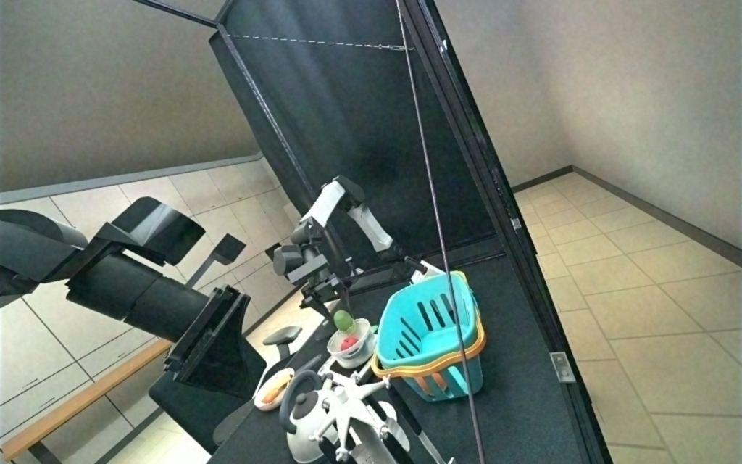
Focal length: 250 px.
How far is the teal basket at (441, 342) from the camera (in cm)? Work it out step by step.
True span: about 23.2 cm
Edges: (403, 288), (423, 398)
Span in the image = sqrt((423 - 403)^2 + (398 - 288)^2) = 112 px
Depth = focal length * true span / span in the image = 250 * 23.2 / 112 = 51.8 cm
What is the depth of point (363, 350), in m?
0.56
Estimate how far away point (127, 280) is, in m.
0.25
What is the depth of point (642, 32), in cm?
119.4
